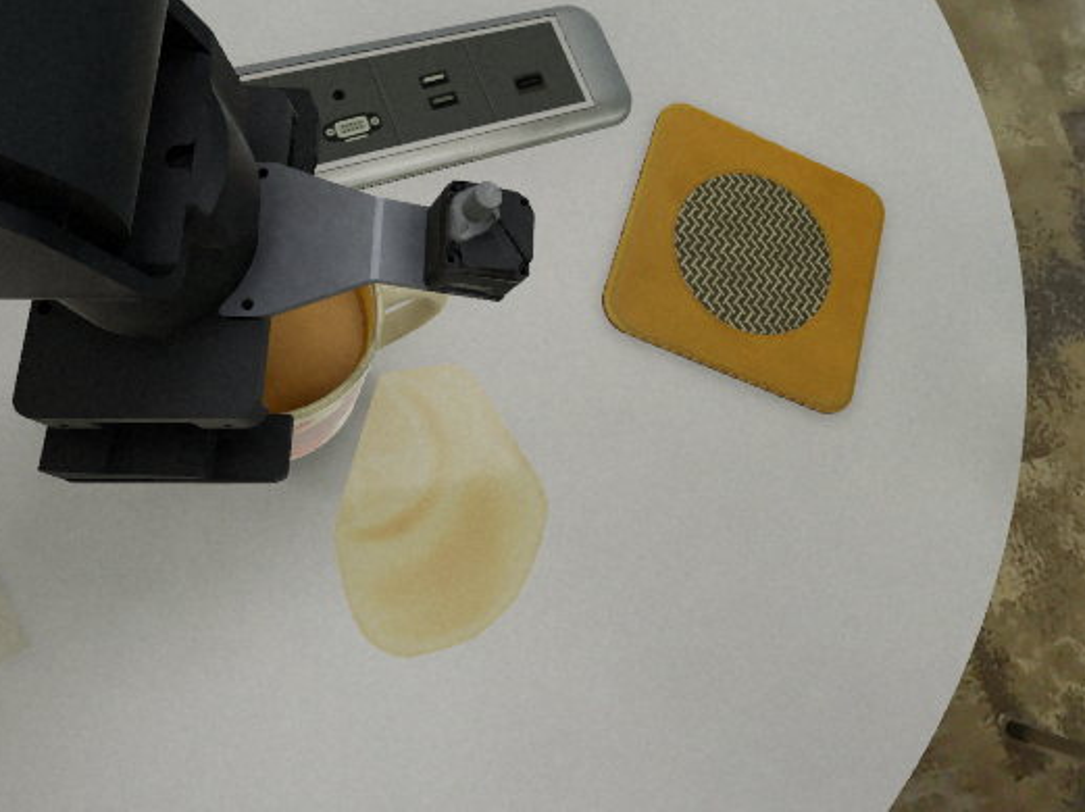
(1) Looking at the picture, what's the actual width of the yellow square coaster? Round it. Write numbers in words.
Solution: Fifteen centimetres
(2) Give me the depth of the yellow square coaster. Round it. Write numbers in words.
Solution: Fifty centimetres
